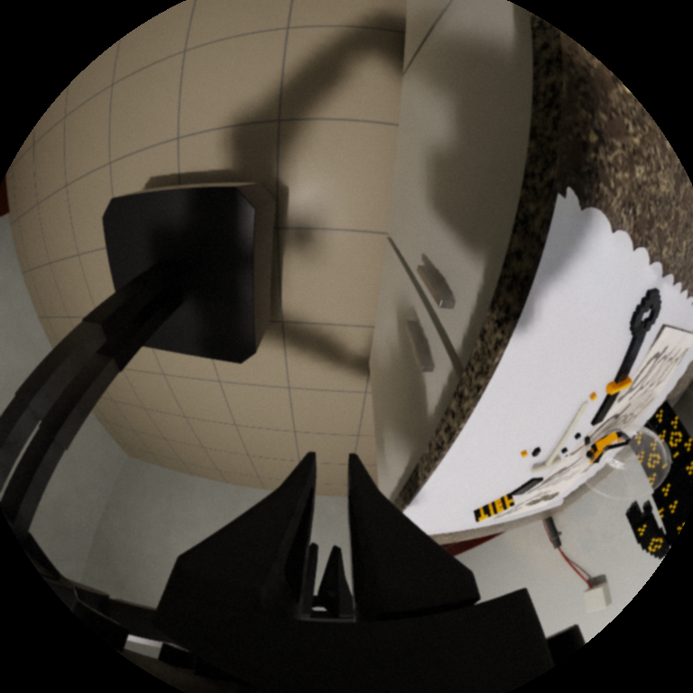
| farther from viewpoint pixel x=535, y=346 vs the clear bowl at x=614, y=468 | The clear bowl at x=614, y=468. |
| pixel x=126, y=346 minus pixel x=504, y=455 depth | 10.0 in. |
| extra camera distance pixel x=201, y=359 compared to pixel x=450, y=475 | 38.4 in. |
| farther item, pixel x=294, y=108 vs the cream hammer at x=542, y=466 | Pixel x=294, y=108. |
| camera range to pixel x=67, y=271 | 34.1 in. |
